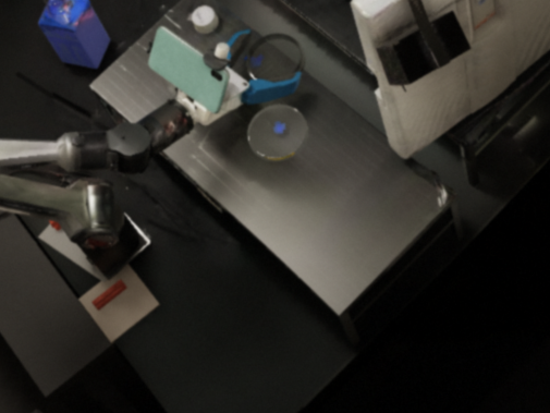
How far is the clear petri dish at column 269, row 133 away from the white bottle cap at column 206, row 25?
23 cm
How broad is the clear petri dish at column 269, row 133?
10 cm
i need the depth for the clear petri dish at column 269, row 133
227 cm
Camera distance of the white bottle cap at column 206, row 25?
238 cm
